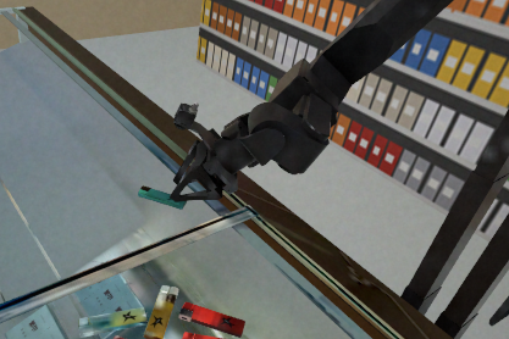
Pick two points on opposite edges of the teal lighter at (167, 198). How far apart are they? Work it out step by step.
True span ≈ 8.2 cm
Opposite edges: (139, 190), (185, 204)
Span in pixels = √((185 - 139)² + (204 - 190)²) = 48 px
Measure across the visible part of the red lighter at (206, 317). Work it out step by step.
True span ≈ 8.1 cm
Opposite edges: (180, 309), (244, 329)
Span in pixels = √((244 - 180)² + (329 - 309)²) = 67 px
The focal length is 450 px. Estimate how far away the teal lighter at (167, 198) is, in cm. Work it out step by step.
Distance = focal length · true span / span in pixels = 450 · 8.2 / 48 = 76.9 cm
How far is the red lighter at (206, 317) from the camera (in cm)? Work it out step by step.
Distance = focal length · true span / span in pixels = 450 · 8.1 / 67 = 54.4 cm
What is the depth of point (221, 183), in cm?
67.7
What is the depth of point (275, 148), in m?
0.63
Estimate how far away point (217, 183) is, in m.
0.68
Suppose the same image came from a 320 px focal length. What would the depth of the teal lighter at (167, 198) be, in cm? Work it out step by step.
Distance = focal length · true span / span in pixels = 320 · 8.2 / 48 = 54.7 cm
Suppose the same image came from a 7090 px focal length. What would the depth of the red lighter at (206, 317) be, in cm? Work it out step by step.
Distance = focal length · true span / span in pixels = 7090 · 8.1 / 67 = 857.1 cm
